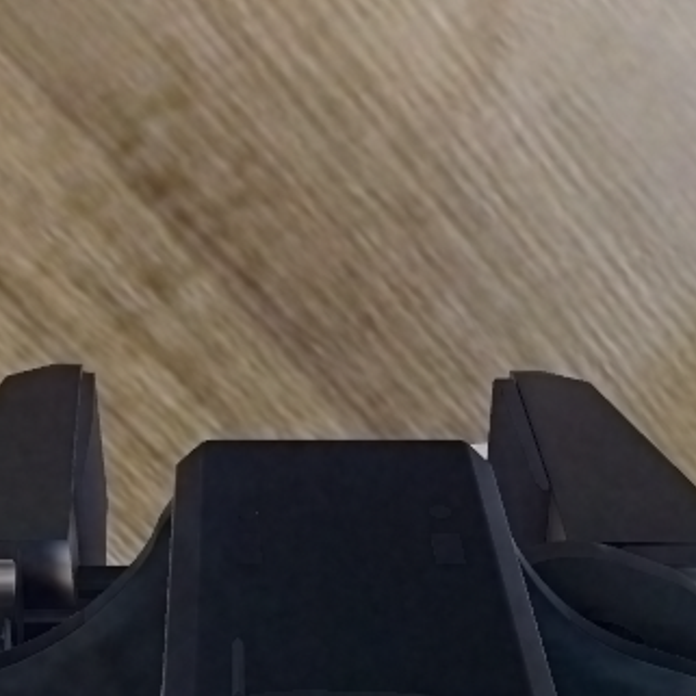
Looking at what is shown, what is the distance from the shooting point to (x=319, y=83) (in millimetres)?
341

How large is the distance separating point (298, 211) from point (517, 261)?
5.2 cm

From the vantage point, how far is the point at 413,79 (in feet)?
1.122

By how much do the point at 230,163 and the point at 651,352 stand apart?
109 mm

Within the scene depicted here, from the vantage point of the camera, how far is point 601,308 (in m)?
0.369

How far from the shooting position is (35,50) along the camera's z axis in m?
0.332

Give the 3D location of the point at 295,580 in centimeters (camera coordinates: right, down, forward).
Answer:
(-0.4, 1.8, 12.4)

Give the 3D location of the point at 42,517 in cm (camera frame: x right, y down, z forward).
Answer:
(-3.3, 1.8, 16.8)

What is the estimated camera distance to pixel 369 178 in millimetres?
351

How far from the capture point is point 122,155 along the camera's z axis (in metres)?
0.344

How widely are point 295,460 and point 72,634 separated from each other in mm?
28

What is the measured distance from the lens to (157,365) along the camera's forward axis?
0.366 m

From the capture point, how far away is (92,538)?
0.609 feet

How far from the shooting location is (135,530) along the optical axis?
385 mm

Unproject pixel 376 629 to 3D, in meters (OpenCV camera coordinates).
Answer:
(0.002, 0.021, 0.119)

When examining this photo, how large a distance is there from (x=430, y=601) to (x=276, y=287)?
0.792ft
